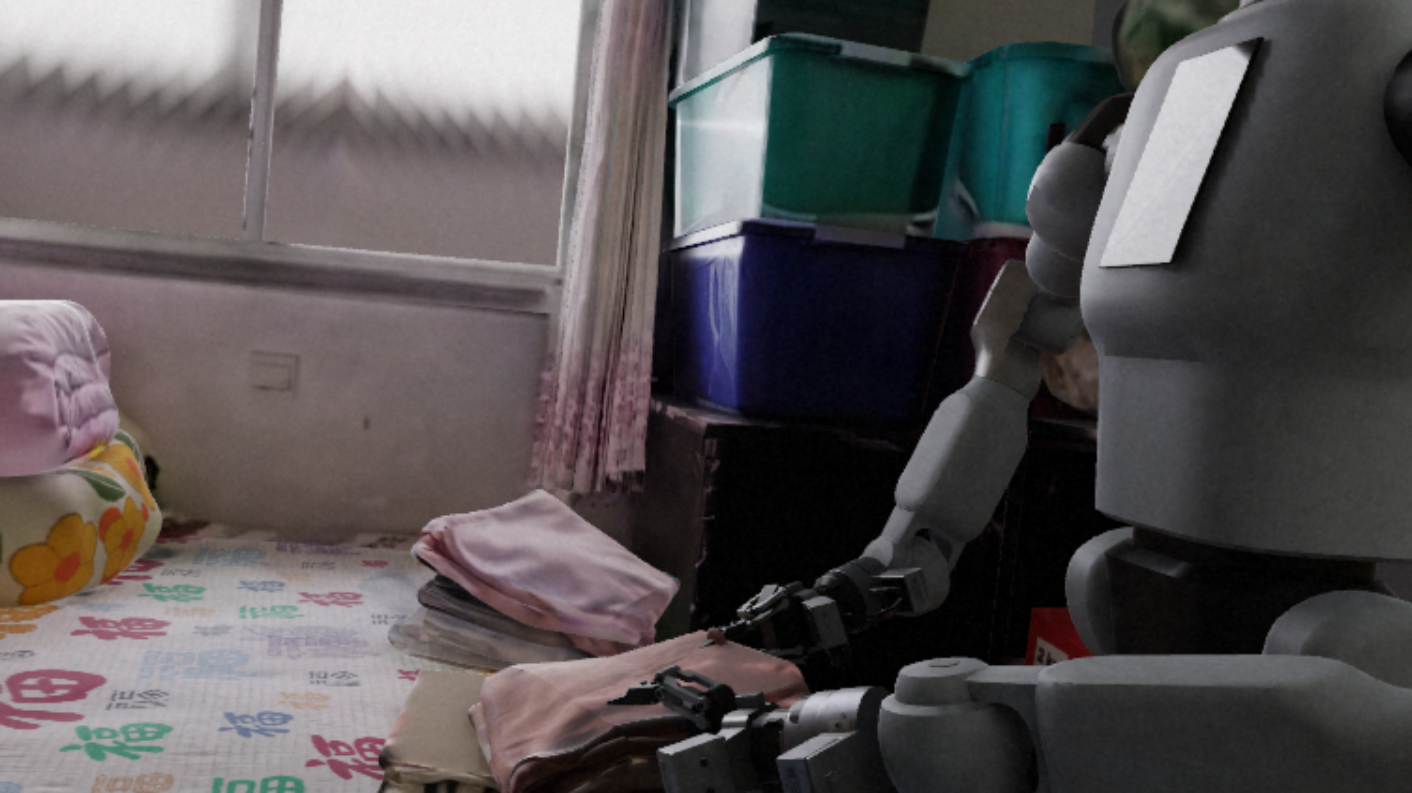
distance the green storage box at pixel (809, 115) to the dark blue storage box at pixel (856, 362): 38cm.
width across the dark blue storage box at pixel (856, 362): 30cm.
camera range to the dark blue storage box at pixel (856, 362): 170cm.
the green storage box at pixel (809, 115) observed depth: 164cm.
